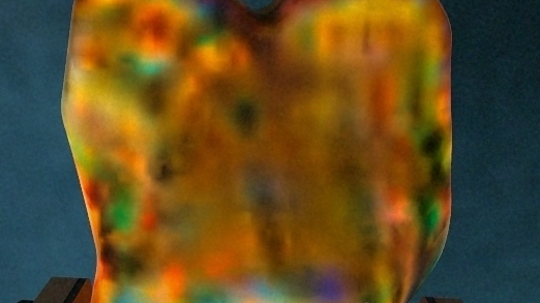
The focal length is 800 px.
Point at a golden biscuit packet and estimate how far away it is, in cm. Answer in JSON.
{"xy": [190, 127], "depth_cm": 12.2}
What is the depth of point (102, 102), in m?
0.116
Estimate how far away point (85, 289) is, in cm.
14.6
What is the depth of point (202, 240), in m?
0.122
